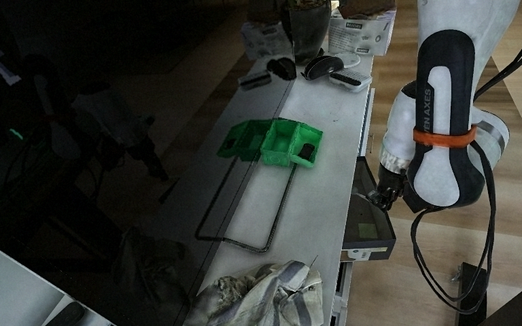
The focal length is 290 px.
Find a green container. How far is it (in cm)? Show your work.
Position in the image: (293, 135)
Endpoints: (264, 140), (318, 148)
Apparent span = sqrt((318 - 264)^2 + (148 - 140)^2) = 55 px
True span ≈ 15.7 cm
Distance = focal length * true span / apparent span = 290 * 15.7 / 55 = 82.8 cm
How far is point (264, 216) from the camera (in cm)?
72.9
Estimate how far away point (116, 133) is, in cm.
36.1
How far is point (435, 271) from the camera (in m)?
1.154
